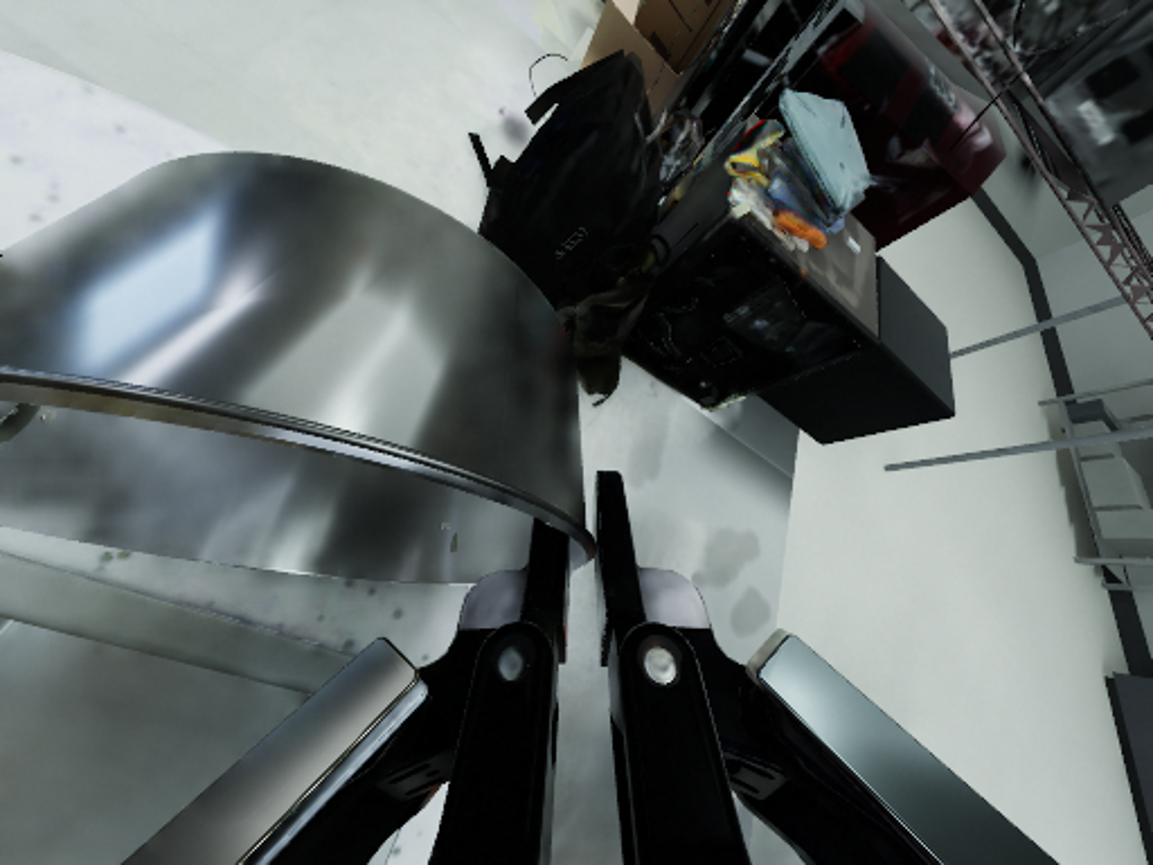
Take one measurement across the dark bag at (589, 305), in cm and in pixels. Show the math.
Real span ≈ 15.9 cm
Edges: (565, 295), (634, 323)
Apparent span = √((634 - 565)² + (323 - 295)²) = 74 px
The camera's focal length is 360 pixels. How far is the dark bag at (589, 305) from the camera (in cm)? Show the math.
Distance = focal length × real span / apparent span = 360 × 15.9 / 74 = 77.4 cm
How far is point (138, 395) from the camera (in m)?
0.032
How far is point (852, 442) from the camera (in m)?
1.403
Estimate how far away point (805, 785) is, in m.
0.044
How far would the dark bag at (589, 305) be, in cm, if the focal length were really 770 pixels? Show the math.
Distance = focal length × real span / apparent span = 770 × 15.9 / 74 = 165.4 cm
